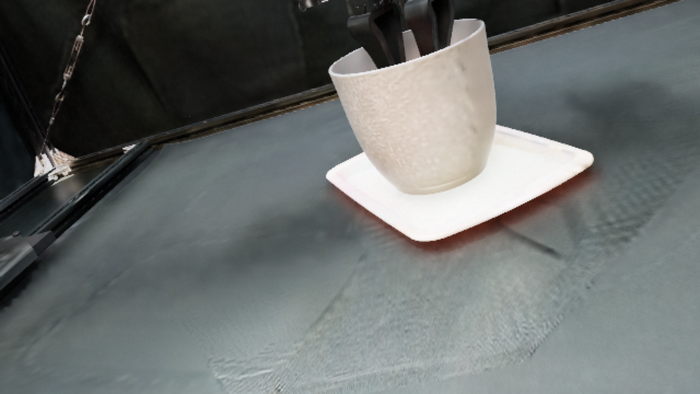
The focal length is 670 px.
<question>I'd like to know which is nearer the camera: the surface at (316, 382) or the surface at (523, 234).</question>
<answer>the surface at (316, 382)</answer>
<question>What's the distance to the surface at (23, 382) from the camera position?</question>
<answer>18.2in</answer>
<question>I'd like the distance from the camera to the round open container at pixel (450, 107).</question>
<answer>18.7in</answer>
<question>Judging from the image, how far is the surface at (662, 88) from the round open container at pixel (450, 107)?</question>
<answer>8.9in</answer>
